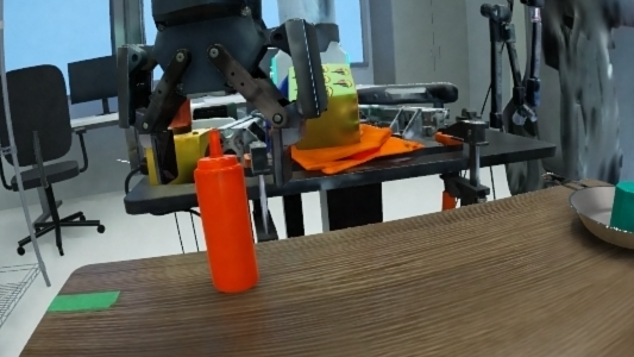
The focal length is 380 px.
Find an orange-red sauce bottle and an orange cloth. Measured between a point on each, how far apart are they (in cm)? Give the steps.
Orange-red sauce bottle: at (230, 250), depth ≈ 24.6 cm
Orange cloth: at (381, 141), depth ≈ 46.9 cm
Difference across the image ≈ 16.0 cm
Depth difference = 46.9 − 24.6 = 22.3 cm
Distance = √(difference across the image² + depth difference²) = √(16.0² + 22.3²) = 27.4 cm
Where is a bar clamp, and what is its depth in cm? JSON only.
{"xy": [468, 133], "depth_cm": 44.7}
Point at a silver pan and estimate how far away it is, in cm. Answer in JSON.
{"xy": [595, 199], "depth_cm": 33.2}
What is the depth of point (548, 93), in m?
0.726
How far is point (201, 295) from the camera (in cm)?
25.0
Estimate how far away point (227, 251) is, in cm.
24.6
